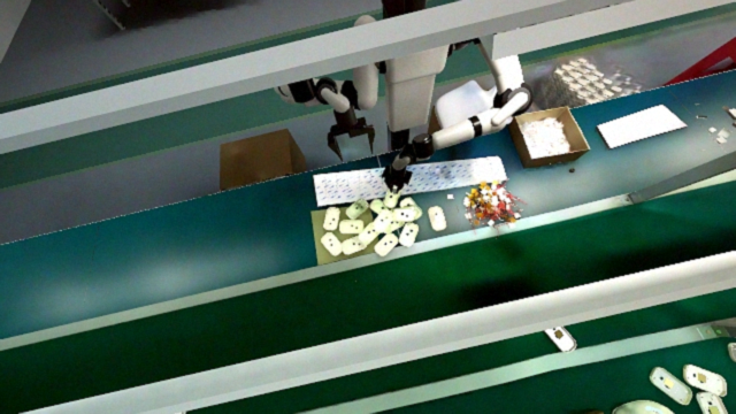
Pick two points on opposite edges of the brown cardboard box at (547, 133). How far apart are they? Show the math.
Real size: about 23.6 cm
Edge pixels: (543, 110), (553, 164)
Size in pixels = sqrt((553 - 543)^2 + (164 - 110)^2) = 55 px
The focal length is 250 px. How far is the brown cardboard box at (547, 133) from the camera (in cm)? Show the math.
Distance from the camera = focal length * real size / size in pixels = 250 * 23.6 / 55 = 107.3 cm
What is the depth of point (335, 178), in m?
1.099
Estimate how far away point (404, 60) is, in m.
0.736
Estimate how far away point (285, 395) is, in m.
0.832
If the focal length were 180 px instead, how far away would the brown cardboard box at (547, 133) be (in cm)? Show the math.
Distance from the camera = focal length * real size / size in pixels = 180 * 23.6 / 55 = 77.2 cm
